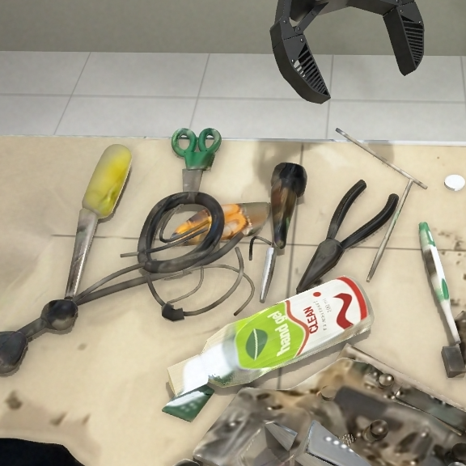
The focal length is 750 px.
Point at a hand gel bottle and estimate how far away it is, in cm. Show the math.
Position in the image: (260, 354)
Opposite edges: (206, 367), (368, 297)
Apparent span = √((368 - 206)² + (367 - 297)²) = 176 px
Actual span ≈ 15.5 cm
Distance from the camera = focal length × actual span / apparent span = 750 × 15.5 / 176 = 66.1 cm
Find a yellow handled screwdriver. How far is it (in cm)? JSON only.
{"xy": [112, 185], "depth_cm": 79.3}
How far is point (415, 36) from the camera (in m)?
0.70
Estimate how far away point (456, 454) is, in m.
0.58
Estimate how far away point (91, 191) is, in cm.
78.3
